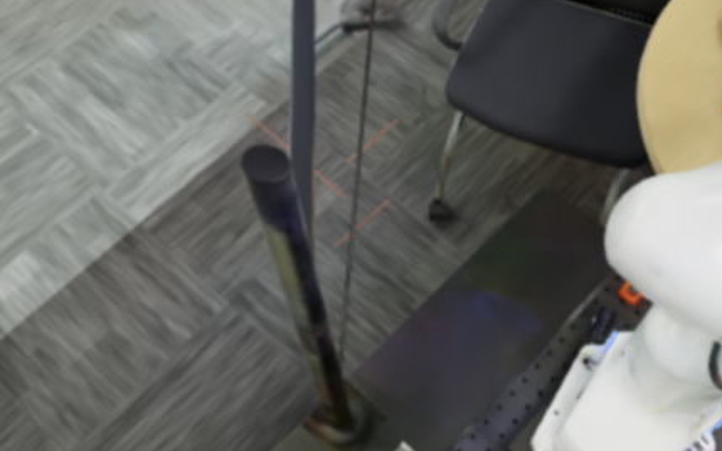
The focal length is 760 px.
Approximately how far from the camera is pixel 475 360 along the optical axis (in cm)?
101.0

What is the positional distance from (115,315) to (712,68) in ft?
4.745

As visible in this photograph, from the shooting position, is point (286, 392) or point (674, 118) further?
point (286, 392)

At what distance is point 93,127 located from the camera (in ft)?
7.222

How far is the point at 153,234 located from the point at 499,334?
1.233m

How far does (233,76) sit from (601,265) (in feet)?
4.870

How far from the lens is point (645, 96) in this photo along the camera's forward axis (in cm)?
130.1

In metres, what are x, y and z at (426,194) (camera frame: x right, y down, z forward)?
(0.176, -0.083, 2.035)

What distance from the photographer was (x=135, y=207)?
2.060 metres

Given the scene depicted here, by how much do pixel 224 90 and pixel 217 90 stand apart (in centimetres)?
2.0

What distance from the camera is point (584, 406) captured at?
0.837 meters

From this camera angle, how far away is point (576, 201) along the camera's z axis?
2001 mm

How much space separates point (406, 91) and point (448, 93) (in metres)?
0.553

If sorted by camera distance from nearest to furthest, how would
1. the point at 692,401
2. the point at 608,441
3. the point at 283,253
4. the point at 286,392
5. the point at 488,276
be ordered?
the point at 283,253 → the point at 692,401 → the point at 608,441 → the point at 488,276 → the point at 286,392

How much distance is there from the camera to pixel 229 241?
1.994 m

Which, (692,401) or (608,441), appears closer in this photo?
(692,401)

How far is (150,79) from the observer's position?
2.278 m

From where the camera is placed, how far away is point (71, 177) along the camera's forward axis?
2119 mm

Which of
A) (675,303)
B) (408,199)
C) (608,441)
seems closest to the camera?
(675,303)

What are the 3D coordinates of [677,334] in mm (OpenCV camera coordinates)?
(298, 102, 708)

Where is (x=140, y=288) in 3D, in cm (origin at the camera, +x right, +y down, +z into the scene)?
(-55.2, 15.8, 194.1)

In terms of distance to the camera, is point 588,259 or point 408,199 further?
point 408,199

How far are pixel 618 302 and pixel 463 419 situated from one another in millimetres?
268
